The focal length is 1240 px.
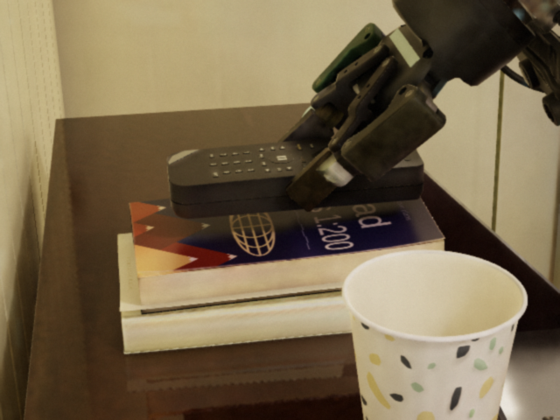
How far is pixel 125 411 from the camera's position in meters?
0.710

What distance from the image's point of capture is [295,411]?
70.7cm

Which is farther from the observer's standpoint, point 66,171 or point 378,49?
point 66,171

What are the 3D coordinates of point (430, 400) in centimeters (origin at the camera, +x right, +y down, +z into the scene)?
(7.1, 9.0, 58.9)

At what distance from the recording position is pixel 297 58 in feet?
5.186

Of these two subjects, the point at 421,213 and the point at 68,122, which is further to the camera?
the point at 68,122

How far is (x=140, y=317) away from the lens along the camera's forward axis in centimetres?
76.2

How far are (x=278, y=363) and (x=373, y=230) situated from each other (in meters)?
0.106

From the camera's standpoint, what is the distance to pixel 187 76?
157.6cm

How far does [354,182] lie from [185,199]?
0.105 meters

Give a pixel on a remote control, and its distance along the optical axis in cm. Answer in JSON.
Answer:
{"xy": [199, 176], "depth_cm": 77.0}

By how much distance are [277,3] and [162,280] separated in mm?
850

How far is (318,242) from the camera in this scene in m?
0.779

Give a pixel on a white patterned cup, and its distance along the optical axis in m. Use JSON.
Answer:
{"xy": [427, 323], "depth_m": 0.657}

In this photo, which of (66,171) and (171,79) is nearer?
(66,171)

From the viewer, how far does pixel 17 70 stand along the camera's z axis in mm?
1057

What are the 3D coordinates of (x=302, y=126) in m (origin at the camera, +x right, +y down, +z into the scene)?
(0.015, -0.055, 0.812)

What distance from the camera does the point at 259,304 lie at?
2.528ft

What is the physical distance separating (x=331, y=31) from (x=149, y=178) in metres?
0.627
